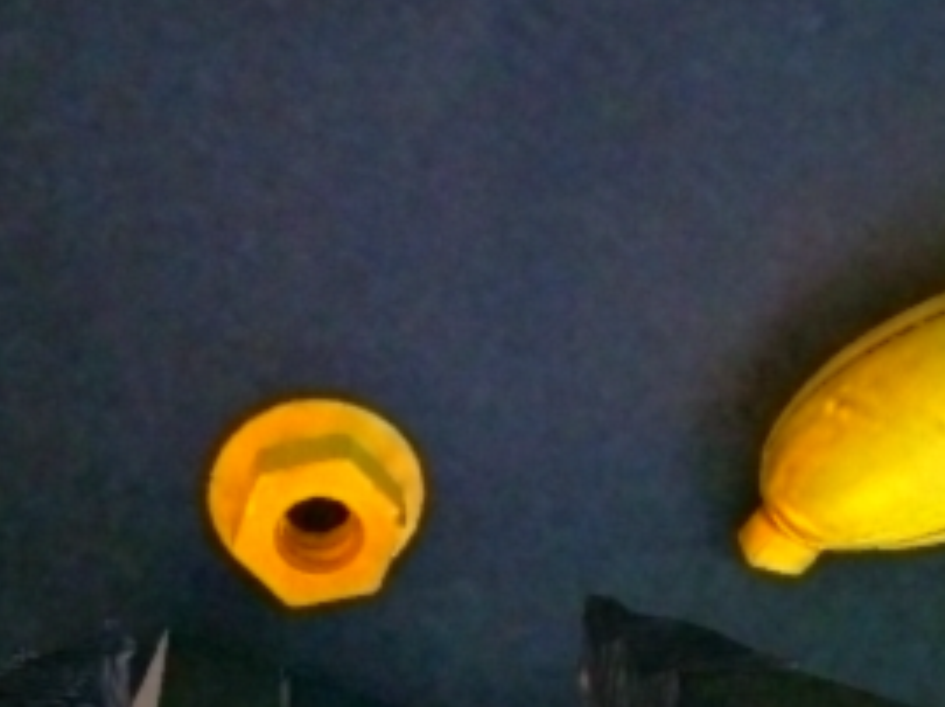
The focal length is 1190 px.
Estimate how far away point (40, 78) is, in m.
0.162
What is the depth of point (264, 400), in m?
0.184
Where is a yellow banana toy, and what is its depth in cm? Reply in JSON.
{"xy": [890, 449], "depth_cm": 15.9}
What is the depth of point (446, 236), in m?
0.173
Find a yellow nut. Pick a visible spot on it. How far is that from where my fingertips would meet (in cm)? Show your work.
Where the fingertips would meet: pixel (354, 634), depth ~ 14.8 cm
Yellow nut: pixel (362, 453), depth ~ 18.1 cm
Ahead = object depth - fingertip depth = 18.1 - 14.8 = 3.3 cm
Right of the fingertips ~ 0.3 cm
Down from the fingertips ~ -2.2 cm
Straight-line distance = sqrt(ahead**2 + right**2 + down**2) = sqrt(3.3**2 + 0.3**2 + (-2.2)**2) = 4.0 cm
